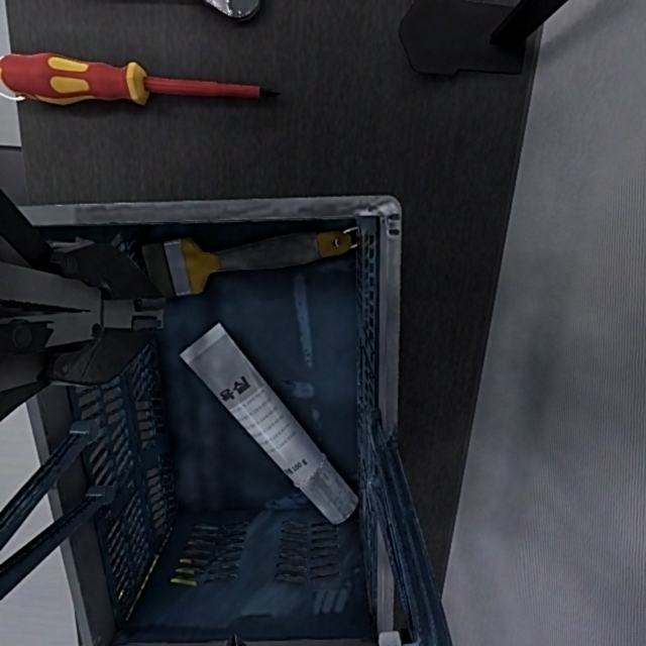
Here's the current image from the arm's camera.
point (643,516) camera depth: 0.184 metres
depth at point (440,254): 0.342 metres
point (399,479) camera depth: 0.187 metres
point (66,368)/point (395,95) closer to camera: point (66,368)
point (440,254) distance from point (395,95): 0.132 metres
